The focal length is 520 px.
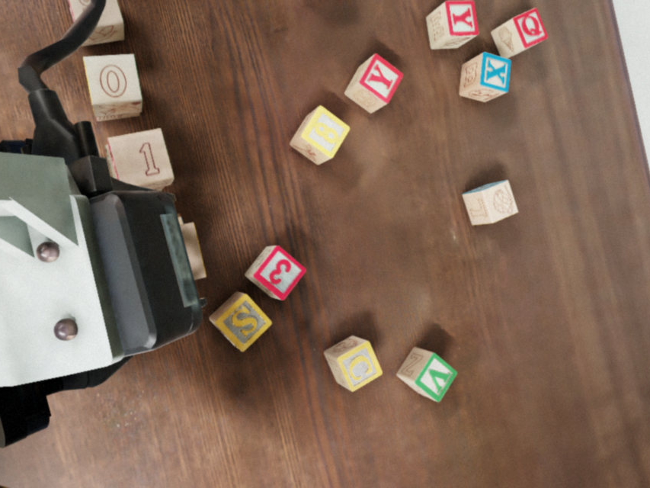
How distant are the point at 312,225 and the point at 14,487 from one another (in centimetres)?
27.7

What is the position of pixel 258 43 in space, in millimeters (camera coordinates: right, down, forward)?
(-52, -158, 411)

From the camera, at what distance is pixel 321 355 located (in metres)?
0.422

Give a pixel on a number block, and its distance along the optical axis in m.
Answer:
(264, 271), 0.377 m

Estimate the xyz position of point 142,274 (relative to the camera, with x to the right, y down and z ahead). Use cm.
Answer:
(-4.5, 0.8, 12.8)

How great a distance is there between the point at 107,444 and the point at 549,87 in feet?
1.619

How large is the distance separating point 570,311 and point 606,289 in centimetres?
5.0

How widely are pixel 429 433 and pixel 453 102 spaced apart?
0.292 meters

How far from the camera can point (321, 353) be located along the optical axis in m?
0.422

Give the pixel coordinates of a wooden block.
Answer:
(493, 204)

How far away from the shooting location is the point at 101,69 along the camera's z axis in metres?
0.313

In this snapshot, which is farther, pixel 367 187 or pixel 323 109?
pixel 367 187

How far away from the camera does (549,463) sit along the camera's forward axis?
50.0 cm

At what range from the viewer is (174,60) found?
387mm

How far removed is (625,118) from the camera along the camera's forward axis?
21.49 inches

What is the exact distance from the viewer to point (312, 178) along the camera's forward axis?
423 mm

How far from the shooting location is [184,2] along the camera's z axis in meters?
0.391

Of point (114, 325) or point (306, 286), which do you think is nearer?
point (114, 325)

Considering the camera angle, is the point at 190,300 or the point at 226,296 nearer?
the point at 190,300
